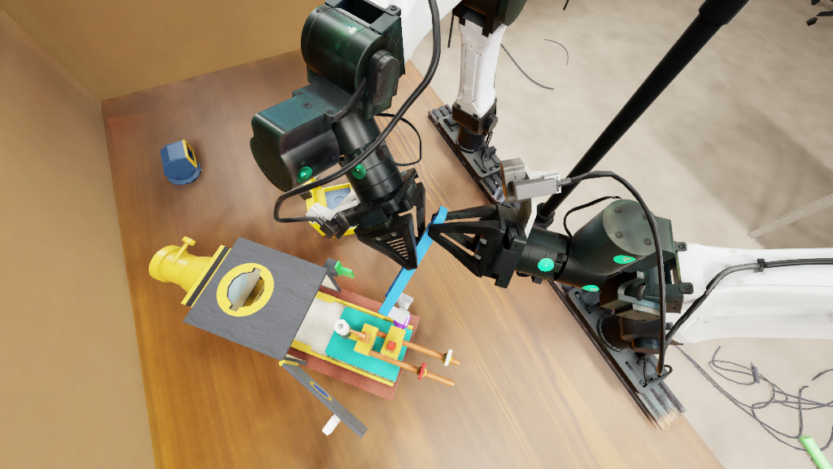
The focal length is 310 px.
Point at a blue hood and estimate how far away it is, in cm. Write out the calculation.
Position in the image: (184, 167)
Endpoints: (172, 143), (187, 183)
Size in pixels = √((187 − 172)² + (183 − 143)²) = 43 px
True size ≈ 8.7 cm
Distance = focal length × true size / size in pixels = 310 × 8.7 / 43 = 62.7 cm
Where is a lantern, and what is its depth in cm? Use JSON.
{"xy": [282, 286], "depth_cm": 45.2}
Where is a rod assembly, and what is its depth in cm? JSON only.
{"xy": [394, 336], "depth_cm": 48.8}
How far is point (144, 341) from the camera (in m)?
0.567
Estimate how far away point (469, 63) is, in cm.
49.9
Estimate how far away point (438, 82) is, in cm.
200.2
